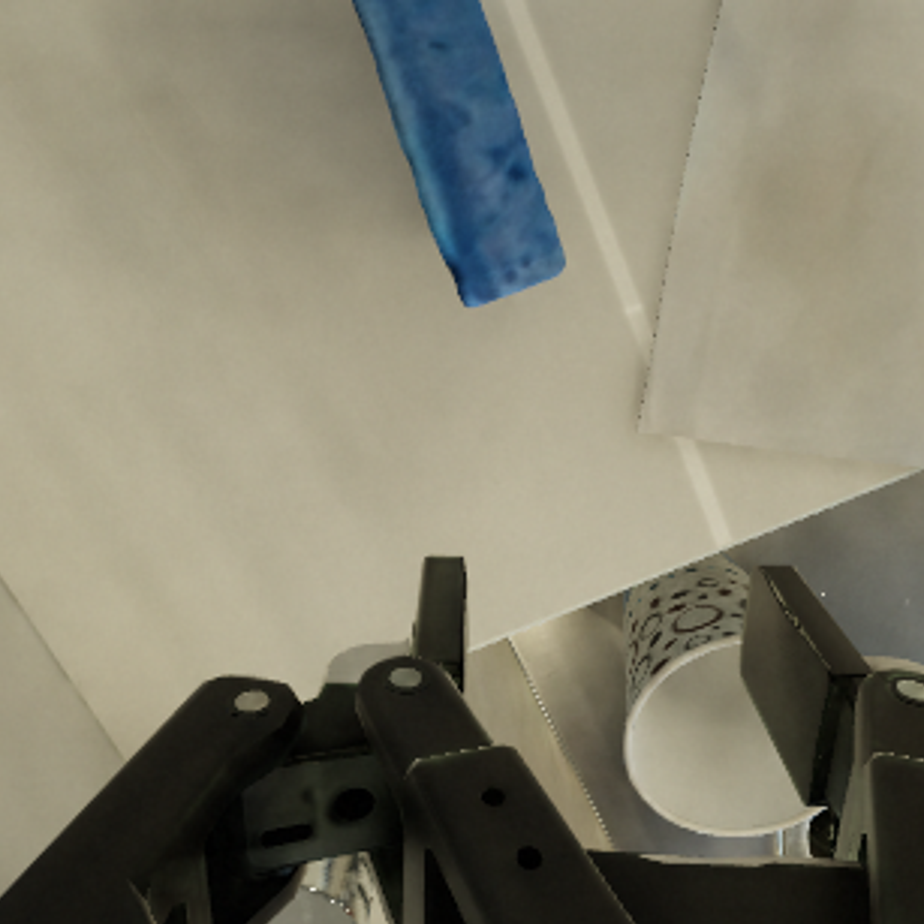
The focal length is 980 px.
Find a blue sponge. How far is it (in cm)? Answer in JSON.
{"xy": [486, 155], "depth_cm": 16.3}
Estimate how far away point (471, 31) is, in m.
0.158
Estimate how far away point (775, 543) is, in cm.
45.1
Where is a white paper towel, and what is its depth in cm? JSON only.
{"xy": [814, 130], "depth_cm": 23.2}
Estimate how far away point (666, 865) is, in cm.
9.7
